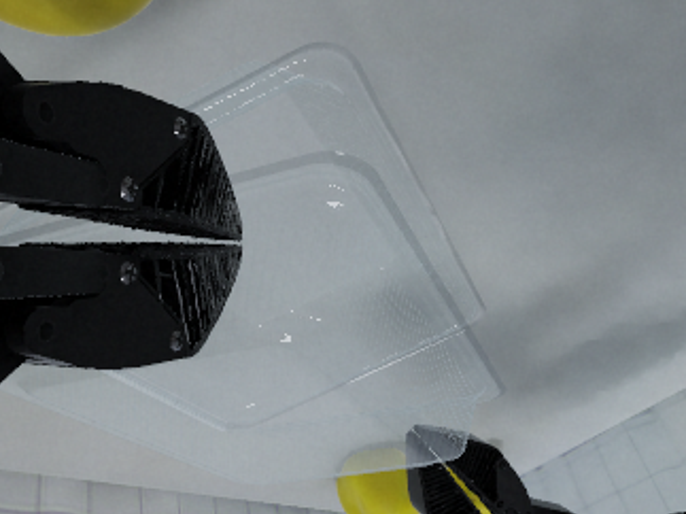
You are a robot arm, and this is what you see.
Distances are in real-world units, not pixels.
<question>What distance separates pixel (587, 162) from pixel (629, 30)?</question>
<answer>9 centimeters</answer>
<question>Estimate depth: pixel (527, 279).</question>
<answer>46 centimeters</answer>
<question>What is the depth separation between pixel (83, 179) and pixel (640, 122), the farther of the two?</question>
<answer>24 centimeters</answer>
